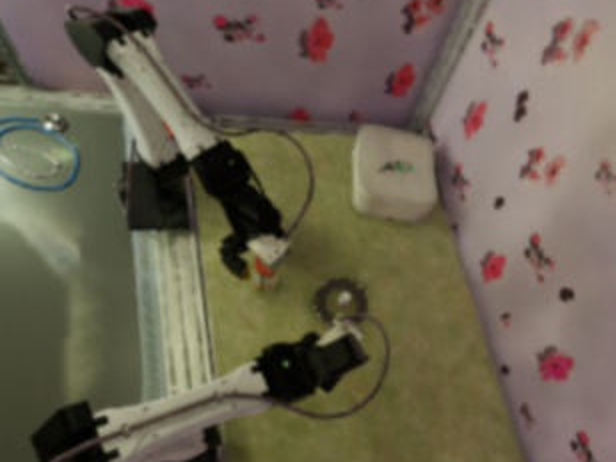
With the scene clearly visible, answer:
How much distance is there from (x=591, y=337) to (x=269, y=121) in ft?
3.649

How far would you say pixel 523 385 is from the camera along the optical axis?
88.6cm

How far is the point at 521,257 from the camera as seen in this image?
0.922m

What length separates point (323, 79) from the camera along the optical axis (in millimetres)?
1304

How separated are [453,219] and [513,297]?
1.228 feet

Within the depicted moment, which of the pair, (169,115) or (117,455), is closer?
(117,455)

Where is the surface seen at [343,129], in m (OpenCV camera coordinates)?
(0.153, -0.306, 1.437)

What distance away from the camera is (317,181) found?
1251 millimetres

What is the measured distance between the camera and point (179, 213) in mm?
1113

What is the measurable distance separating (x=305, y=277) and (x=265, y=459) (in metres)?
0.453

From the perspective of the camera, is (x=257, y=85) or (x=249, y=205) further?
(x=257, y=85)

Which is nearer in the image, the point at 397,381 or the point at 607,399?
the point at 607,399

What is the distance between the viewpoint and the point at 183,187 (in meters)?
1.127

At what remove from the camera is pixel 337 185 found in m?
1.253

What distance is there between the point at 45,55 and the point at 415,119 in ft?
3.130

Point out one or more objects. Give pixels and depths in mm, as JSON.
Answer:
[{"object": "white container", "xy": [411, 187], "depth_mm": 1171}, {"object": "stethoscope", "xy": [49, 121], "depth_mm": 1206}]

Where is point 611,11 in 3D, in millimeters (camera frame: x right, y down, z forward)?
(564, -397, 714)

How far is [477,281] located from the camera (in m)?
1.111
